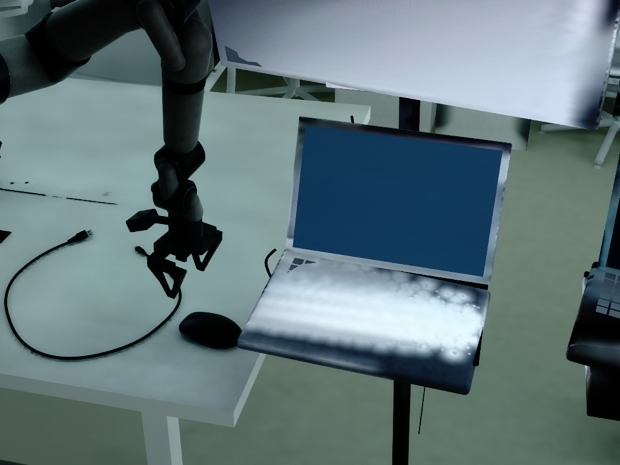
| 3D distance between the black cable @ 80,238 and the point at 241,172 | 0.44 metres |
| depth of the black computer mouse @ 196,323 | 1.58 metres |
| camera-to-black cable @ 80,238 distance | 1.86 metres |
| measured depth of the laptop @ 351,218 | 1.51 metres |
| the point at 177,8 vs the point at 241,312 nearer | The point at 177,8 |
